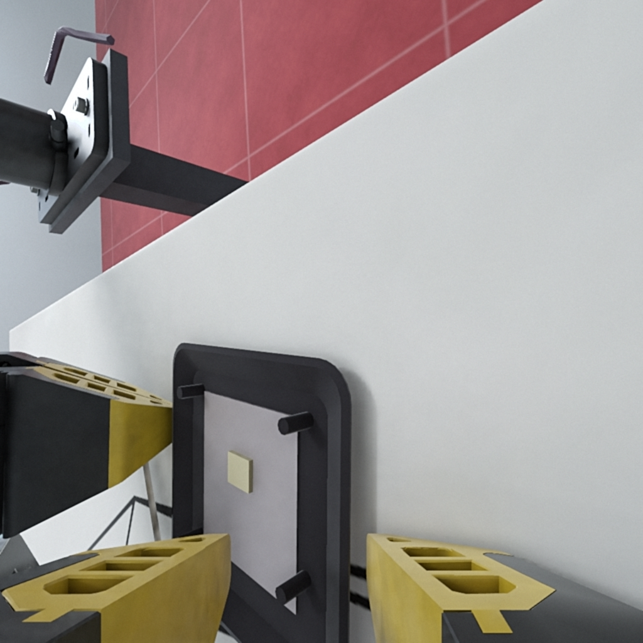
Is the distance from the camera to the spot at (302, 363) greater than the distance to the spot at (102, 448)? No
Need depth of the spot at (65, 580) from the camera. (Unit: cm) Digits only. 6.2
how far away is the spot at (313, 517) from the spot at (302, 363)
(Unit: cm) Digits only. 4.9
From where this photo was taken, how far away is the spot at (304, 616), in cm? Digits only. 12.0
